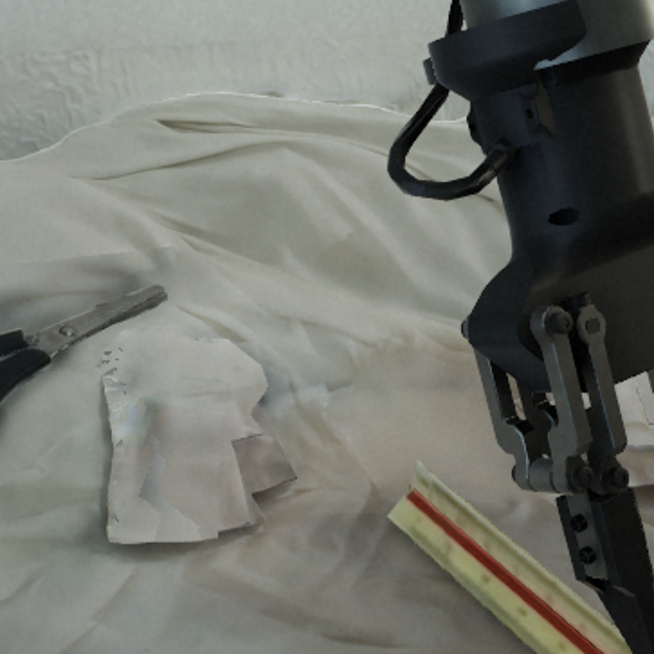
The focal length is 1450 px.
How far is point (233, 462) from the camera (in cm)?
56.2
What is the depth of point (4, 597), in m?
0.506
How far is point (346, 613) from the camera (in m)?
0.510
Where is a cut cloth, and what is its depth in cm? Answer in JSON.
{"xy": [195, 469], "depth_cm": 55.6}
